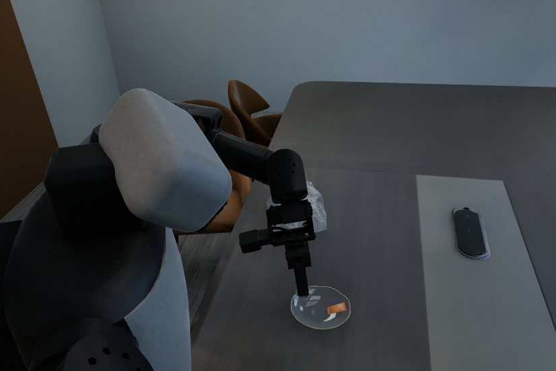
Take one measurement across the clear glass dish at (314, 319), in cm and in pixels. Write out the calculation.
True size ~ 15.4 cm
Opposite edges: (290, 307), (350, 307)
Size in pixels = 350 - 290 = 60 px
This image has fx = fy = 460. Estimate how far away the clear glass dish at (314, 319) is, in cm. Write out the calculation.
Distance from the camera = focal length * true size / size in pixels = 460 * 15.4 / 60 = 118.1 cm
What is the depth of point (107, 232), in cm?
51.7
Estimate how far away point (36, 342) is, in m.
0.45
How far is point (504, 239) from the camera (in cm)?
141.4
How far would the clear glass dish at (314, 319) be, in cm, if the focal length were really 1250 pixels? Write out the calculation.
Distance from the camera = focal length * true size / size in pixels = 1250 * 15.4 / 60 = 320.8 cm
